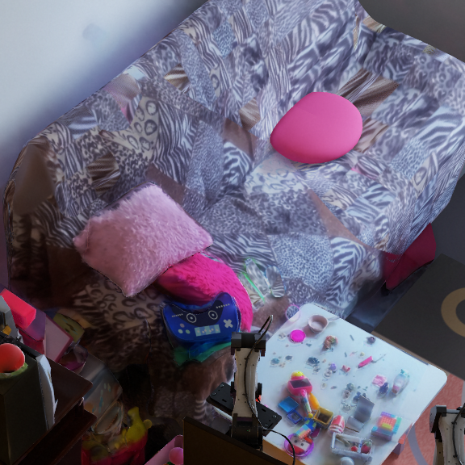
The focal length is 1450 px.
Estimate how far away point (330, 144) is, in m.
5.262
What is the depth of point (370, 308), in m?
5.363
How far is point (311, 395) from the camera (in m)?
4.574
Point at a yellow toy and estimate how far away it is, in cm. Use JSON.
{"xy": [139, 430], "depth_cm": 468.5}
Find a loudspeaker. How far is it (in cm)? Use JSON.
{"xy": [0, 402], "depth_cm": 374.2}
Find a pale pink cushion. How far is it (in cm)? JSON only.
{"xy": [138, 219], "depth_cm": 460.8}
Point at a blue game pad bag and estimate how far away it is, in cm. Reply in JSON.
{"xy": [218, 333], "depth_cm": 446.3}
